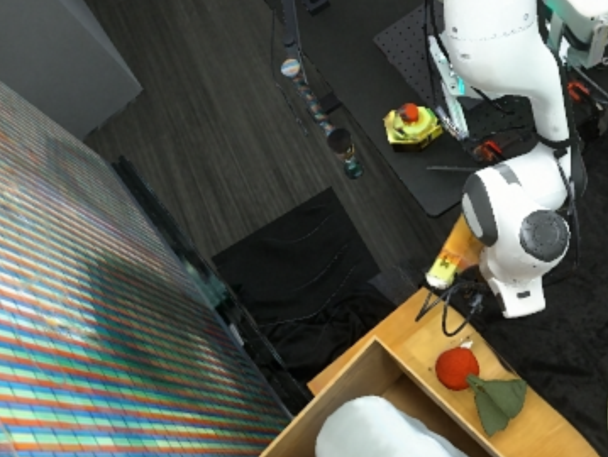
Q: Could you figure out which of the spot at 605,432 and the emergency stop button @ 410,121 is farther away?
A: emergency stop button @ 410,121
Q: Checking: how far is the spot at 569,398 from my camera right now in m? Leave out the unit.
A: 1.11
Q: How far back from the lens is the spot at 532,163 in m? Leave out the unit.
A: 0.86
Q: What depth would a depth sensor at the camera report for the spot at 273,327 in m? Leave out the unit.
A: 2.27
